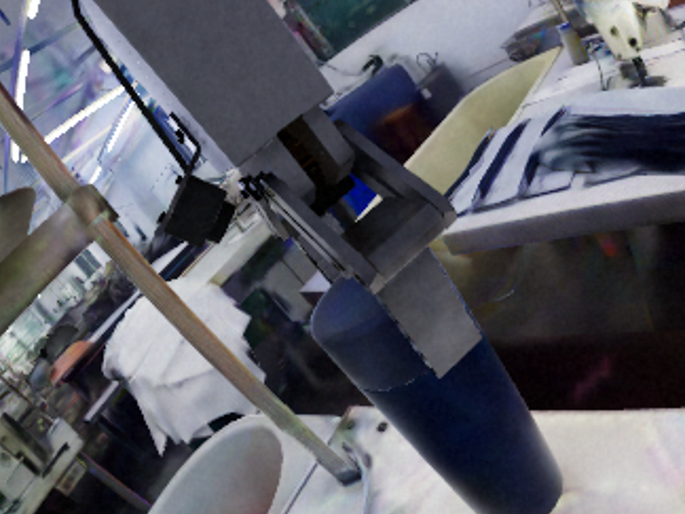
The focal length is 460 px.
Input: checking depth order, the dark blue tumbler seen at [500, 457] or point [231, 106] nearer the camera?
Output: point [231, 106]
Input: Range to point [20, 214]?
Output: approx. 20.3 cm
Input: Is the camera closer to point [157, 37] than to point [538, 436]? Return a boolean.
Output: true
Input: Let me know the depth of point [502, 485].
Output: approx. 21.4 cm
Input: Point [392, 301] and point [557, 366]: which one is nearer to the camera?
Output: point [392, 301]
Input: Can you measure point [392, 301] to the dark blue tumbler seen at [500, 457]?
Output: approx. 12.2 cm
